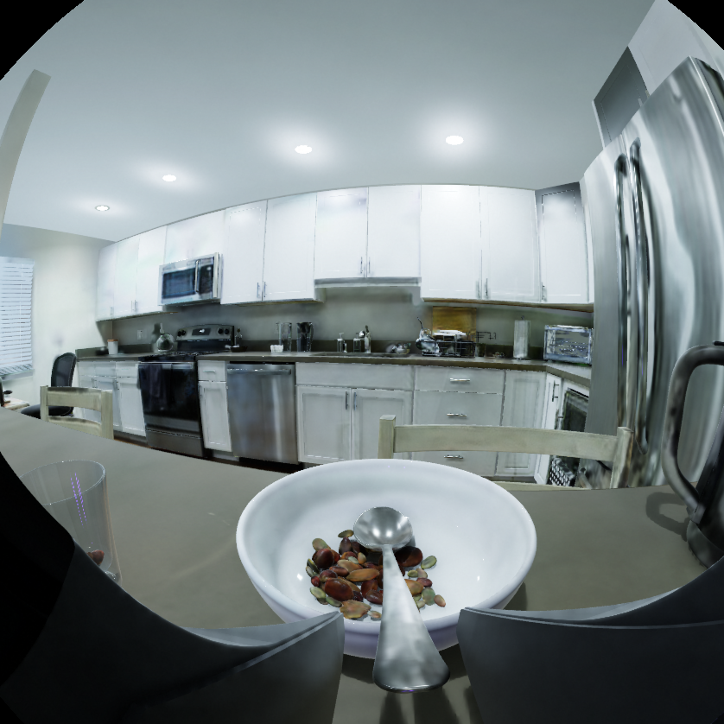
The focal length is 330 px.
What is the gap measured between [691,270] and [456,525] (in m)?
0.77

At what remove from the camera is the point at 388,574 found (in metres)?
0.12

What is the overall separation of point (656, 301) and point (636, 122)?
52.8 centimetres

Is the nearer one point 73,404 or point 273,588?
point 273,588

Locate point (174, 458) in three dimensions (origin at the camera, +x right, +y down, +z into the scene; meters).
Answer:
(-0.267, 0.131, 0.411)

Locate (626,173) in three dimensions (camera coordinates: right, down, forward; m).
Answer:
(0.777, -0.591, 0.670)

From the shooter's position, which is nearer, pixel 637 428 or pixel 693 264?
pixel 693 264

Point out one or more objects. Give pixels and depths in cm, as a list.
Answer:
- chair [456,438]: 54.5 cm
- silver spoon [418,671]: 5.5 cm

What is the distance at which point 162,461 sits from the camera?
1.294 feet

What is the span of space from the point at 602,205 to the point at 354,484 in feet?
3.98

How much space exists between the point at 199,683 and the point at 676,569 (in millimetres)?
320

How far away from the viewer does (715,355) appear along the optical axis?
0.522 feet

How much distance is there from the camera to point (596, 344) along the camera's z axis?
0.99 m

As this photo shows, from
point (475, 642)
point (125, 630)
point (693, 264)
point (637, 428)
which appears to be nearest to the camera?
point (125, 630)

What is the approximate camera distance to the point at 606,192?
0.81 metres

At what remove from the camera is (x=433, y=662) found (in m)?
0.06

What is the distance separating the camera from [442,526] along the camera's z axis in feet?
0.70

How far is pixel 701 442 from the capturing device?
0.41 m
